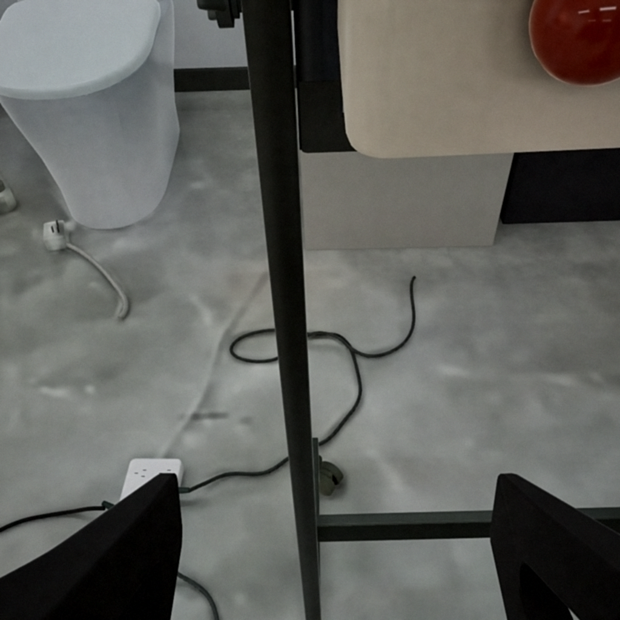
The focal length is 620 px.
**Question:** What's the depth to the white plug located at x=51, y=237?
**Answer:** ~150.8 centimeters

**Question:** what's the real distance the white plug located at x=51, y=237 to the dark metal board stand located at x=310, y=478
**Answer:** ~121.7 centimeters

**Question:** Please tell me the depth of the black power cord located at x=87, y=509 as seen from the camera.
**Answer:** ~101.8 centimeters

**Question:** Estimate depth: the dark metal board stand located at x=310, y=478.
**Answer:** ~51.2 centimeters

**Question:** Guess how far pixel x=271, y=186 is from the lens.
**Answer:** ~30.7 centimeters

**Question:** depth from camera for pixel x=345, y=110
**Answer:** ~19.7 centimeters

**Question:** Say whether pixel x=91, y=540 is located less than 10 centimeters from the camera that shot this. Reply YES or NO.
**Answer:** YES

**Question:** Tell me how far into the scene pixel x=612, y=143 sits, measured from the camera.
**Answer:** ~18.7 centimeters

